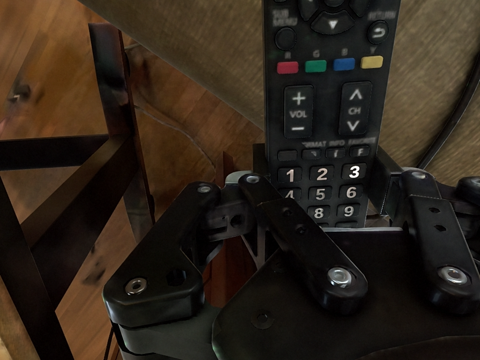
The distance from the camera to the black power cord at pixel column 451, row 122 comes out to 0.220 metres.
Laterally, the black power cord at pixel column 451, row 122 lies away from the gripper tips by 0.110 metres right.
